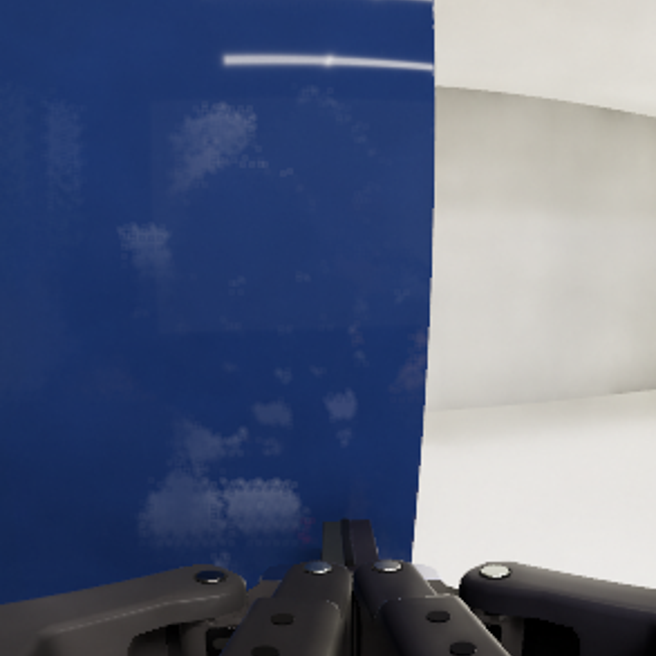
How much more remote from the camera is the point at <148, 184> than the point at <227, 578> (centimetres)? 3.3 centimetres.
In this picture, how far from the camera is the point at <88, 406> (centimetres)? 12.9 centimetres.
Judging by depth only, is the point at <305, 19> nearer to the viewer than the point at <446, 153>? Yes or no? Yes.
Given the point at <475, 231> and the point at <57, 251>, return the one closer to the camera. The point at <57, 251>.
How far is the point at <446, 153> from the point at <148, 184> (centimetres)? 40.3 centimetres.
